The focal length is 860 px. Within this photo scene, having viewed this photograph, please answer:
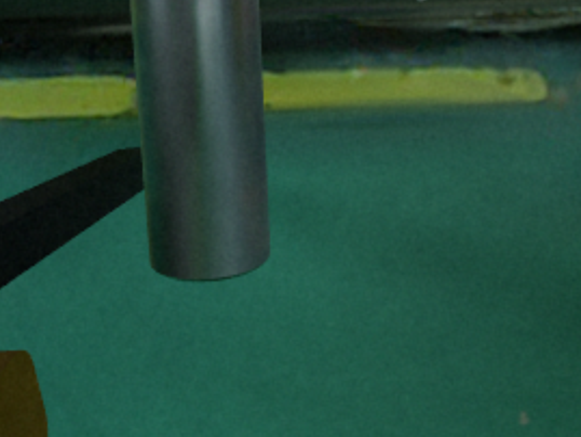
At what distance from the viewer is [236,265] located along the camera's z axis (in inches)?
6.76

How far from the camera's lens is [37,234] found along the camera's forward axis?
0.689m

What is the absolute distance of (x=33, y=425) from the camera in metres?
0.099

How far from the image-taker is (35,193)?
29.78 inches

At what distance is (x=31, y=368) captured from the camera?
0.098m

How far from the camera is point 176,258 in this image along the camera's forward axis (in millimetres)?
171

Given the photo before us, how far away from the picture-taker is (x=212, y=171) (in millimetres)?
164
